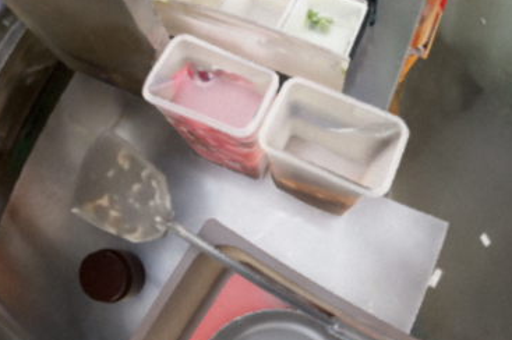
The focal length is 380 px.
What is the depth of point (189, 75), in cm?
48.4
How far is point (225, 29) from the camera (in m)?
0.477
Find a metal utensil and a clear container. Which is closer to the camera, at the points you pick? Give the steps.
Metal utensil: at (129, 177), depth ≈ 39.2 cm
Clear container: at (349, 153), depth ≈ 55.4 cm
Depths: 39.2 < 55.4
Closer to the camera: metal utensil
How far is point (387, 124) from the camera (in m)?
0.409
